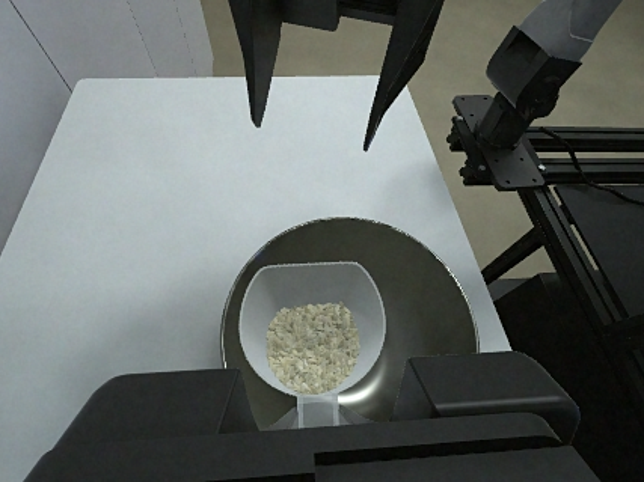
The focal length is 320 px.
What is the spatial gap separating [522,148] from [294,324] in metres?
0.464

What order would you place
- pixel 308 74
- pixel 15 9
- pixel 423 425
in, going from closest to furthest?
pixel 423 425
pixel 15 9
pixel 308 74

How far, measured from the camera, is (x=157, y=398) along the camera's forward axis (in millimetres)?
43

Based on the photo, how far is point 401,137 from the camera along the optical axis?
0.528 m

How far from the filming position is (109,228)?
1.358 feet

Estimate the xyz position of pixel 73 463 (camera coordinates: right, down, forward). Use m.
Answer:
(-0.026, 0.023, 0.034)

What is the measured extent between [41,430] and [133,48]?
88.9cm

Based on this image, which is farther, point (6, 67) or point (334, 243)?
point (6, 67)

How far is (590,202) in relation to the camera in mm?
490

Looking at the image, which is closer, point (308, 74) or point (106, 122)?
point (106, 122)

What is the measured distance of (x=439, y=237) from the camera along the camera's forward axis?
0.432m

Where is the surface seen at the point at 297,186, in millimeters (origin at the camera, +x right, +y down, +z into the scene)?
(-34, -79, 465)

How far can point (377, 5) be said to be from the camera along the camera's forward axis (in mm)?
210

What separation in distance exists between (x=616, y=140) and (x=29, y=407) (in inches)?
34.17

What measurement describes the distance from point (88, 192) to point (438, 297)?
1.513 ft

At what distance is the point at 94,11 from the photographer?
0.679 meters

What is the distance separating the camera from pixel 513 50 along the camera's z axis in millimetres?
383

